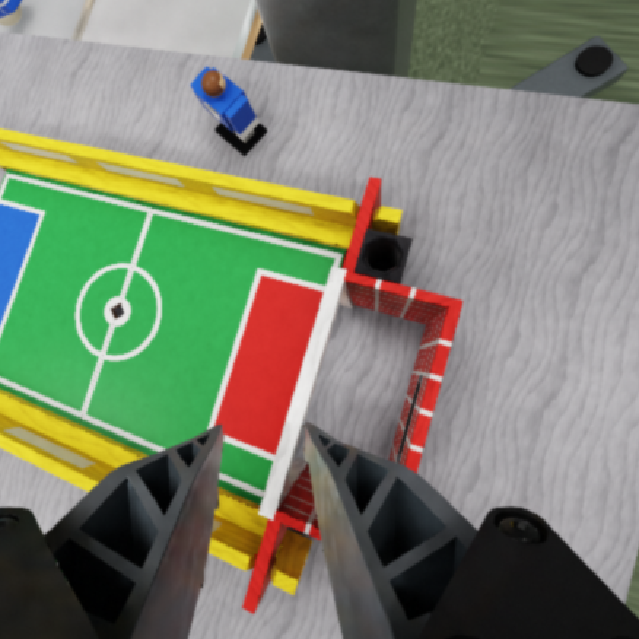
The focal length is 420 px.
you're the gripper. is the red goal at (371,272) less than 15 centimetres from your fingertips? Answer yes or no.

Yes.

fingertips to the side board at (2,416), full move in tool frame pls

Left by 14.7 centimetres, down by 4.1 centimetres, forward by 11.3 centimetres.

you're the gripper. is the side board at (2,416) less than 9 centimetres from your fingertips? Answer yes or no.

No.

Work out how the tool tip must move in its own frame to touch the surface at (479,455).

Right by 9.8 centimetres, down by 4.0 centimetres, forward by 6.9 centimetres.

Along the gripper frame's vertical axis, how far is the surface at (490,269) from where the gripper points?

Up by 4.4 centimetres.

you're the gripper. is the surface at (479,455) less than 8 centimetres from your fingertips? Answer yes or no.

No.

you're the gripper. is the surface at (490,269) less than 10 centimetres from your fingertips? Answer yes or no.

No.

